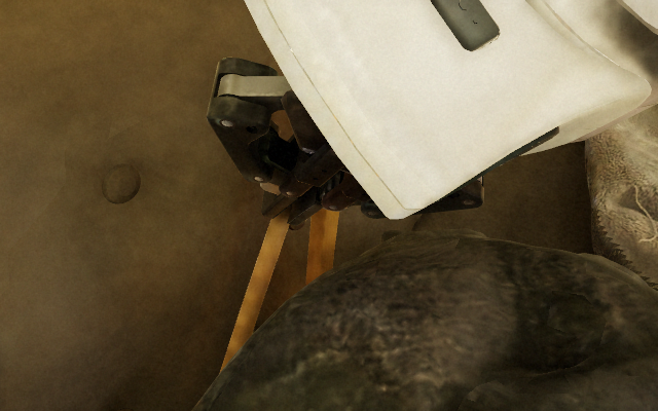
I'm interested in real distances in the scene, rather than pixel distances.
distance from pixel (255, 144) to pixel (0, 7) is roughly 13.1 centimetres
distance from pixel (240, 396) to pixel (357, 224) is roughly 21.4 centimetres
distance from pixel (71, 100) to pixel (223, 244) is roughly 11.2 centimetres
The camera is separated from pixel (357, 224) by 45.4 centimetres.
In this image, the depth of pixel (223, 244) is roughly 34.3 centimetres.
